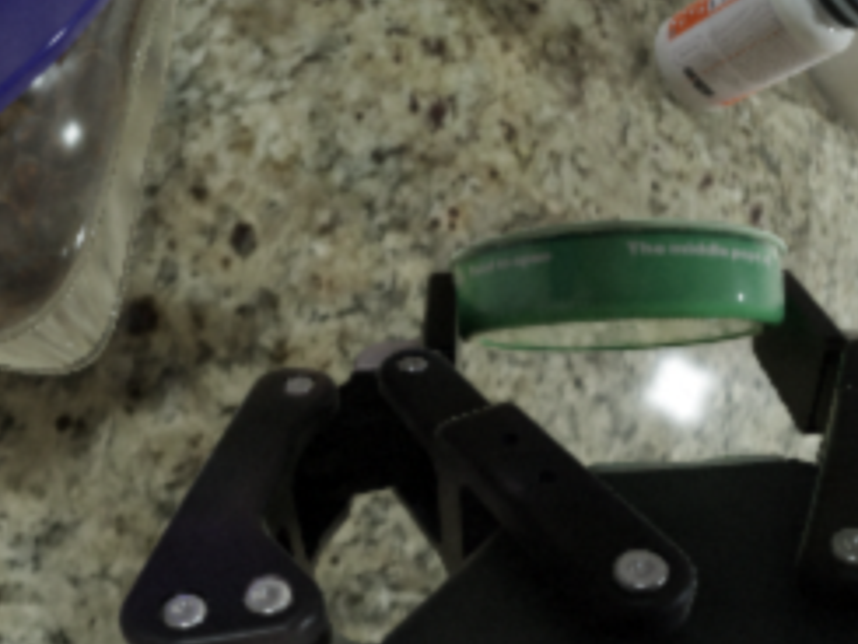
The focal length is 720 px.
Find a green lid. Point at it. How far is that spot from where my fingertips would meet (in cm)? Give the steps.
Where the fingertips would meet: pixel (606, 297), depth: about 17.0 cm
Green lid: pixel (649, 278), depth: about 11.9 cm
Ahead = object depth - fingertip depth = 11.9 - 17.0 = -5.1 cm
Right of the fingertips: about -0.2 cm
Down from the fingertips: about -0.5 cm
Distance = sqrt(ahead^2 + right^2 + down^2) = sqrt((-5.1)^2 + (-0.2)^2 + (-0.5)^2) = 5.1 cm
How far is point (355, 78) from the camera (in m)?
0.253
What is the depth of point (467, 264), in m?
0.141
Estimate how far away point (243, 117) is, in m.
0.232
